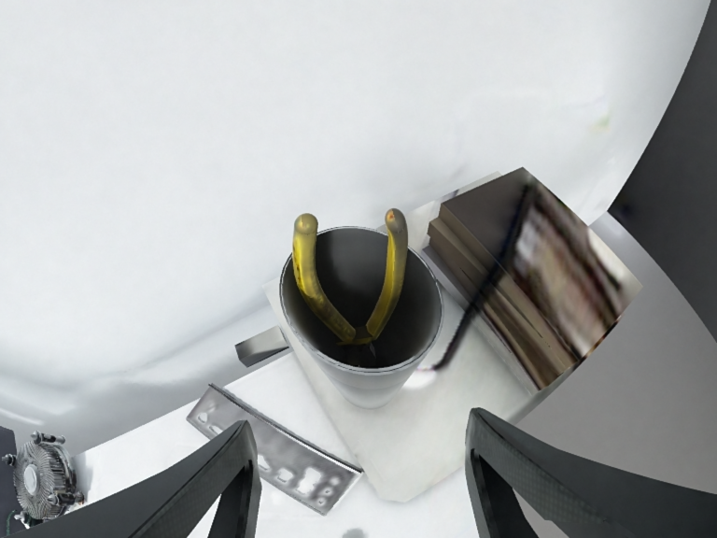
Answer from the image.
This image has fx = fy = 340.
Q: Now find how far the silver cpu cooler at (x=35, y=455) is from the yellow handled pliers at (x=302, y=232).
A: 40.8 centimetres
Q: From where this photo was taken, how far away is point (x=305, y=286)?
A: 16.5 centimetres
Q: Which is at less depth: the yellow handled pliers at (x=302, y=232) or the metal port shield plate at (x=276, y=450)?
A: the yellow handled pliers
Q: Quick one: how much further out is point (x=508, y=371) than point (x=583, y=313)?
A: 5.5 centimetres
Q: I want to know how far the silver cpu cooler at (x=35, y=455) is from the camera.
A: 20.5 centimetres
Q: Looking at this photo, what's the depth of point (x=183, y=513)?
A: 4.3 centimetres
Q: How far is point (x=633, y=172) from me, looking through this camera?
A: 114.7 centimetres
Q: Please identify which of point (x=402, y=271) and point (x=222, y=501) is nearest the camera.
A: point (x=222, y=501)
